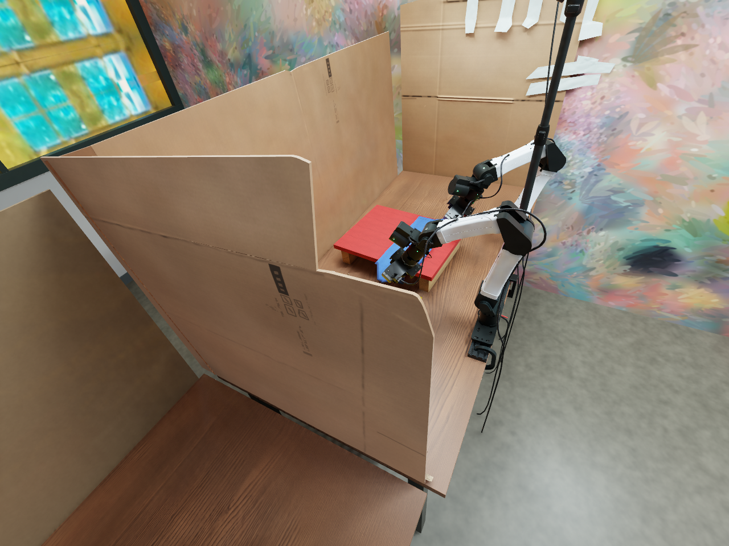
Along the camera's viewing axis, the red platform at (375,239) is 1.47 m out.
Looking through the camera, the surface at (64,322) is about 0.79 m away.
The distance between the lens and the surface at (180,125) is 0.87 m.
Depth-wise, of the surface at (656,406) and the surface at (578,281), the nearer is the surface at (656,406).
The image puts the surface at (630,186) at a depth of 1.66 m.
